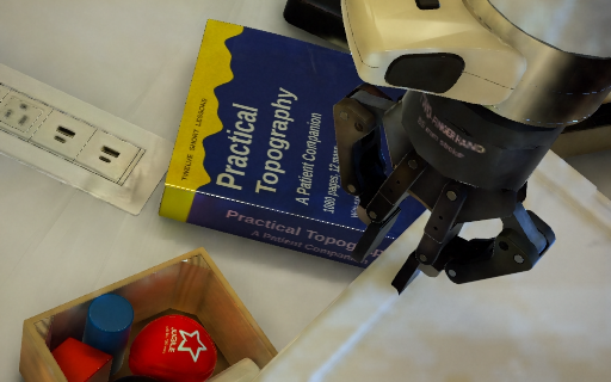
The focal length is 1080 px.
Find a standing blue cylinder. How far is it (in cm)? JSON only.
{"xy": [113, 319], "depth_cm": 68.0}
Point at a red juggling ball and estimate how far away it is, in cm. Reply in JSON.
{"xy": [189, 362], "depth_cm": 69.0}
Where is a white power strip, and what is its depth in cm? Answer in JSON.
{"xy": [55, 143], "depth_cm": 83.2}
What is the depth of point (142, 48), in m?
0.923
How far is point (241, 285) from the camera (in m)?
0.797
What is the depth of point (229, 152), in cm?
81.6
